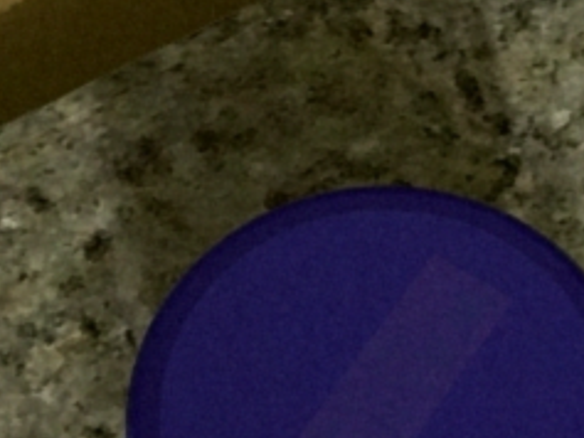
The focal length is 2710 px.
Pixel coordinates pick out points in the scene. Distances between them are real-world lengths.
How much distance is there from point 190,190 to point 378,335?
0.224 m

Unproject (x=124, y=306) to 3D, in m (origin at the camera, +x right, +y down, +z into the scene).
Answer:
(-0.050, 0.026, 0.802)

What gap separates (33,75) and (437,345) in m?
0.380

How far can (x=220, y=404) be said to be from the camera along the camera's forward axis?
0.597 meters

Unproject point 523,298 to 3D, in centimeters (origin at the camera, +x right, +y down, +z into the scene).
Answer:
(5.2, 1.8, 60.6)

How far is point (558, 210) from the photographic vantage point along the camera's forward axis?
31.88 inches

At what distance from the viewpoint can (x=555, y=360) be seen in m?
0.598

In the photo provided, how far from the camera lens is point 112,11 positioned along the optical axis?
0.963m

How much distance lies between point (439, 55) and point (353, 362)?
0.252m

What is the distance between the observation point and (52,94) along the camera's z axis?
3.110ft

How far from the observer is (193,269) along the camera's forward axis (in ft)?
2.012

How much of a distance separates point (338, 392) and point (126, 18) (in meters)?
0.386

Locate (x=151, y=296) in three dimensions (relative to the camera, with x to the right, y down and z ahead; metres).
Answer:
(-0.042, 0.023, 0.803)

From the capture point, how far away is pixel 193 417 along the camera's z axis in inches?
23.48

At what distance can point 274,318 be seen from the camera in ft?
1.990

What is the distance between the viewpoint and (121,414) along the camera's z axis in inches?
30.94
